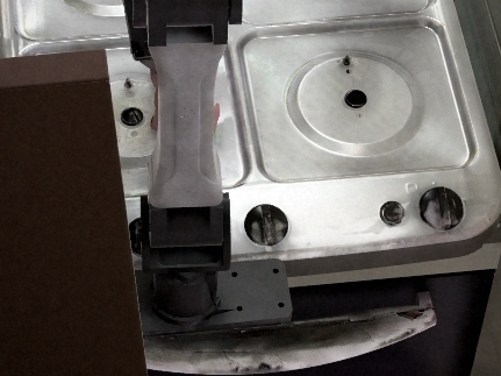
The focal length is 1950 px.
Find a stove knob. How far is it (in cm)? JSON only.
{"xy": [446, 213], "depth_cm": 203.6}
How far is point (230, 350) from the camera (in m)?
2.06
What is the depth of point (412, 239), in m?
2.04
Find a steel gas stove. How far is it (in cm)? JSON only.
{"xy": [470, 255], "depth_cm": 209.4}
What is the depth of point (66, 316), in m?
0.76
